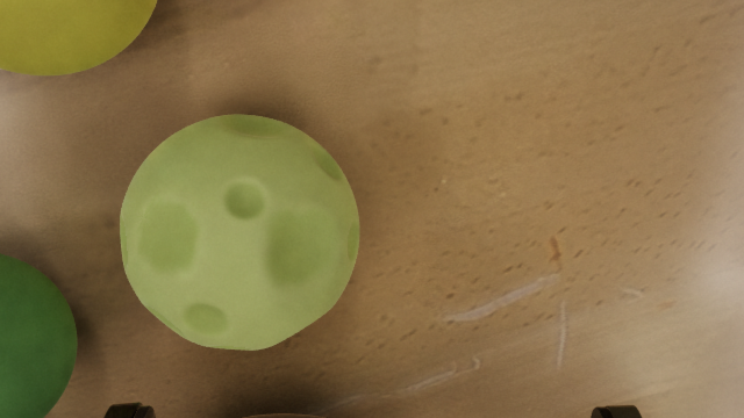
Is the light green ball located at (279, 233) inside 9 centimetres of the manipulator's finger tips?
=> yes
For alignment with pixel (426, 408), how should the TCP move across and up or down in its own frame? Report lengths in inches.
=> right 1 inch / down 3 inches
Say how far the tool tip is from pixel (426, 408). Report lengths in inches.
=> 4 inches
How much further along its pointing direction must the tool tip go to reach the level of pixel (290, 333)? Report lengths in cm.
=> 3 centimetres
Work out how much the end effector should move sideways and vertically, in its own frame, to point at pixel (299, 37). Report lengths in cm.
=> left 2 centimetres / up 6 centimetres
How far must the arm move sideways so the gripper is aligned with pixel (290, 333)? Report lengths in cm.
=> left 2 centimetres
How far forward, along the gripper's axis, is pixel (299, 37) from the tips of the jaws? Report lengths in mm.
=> 87 millimetres
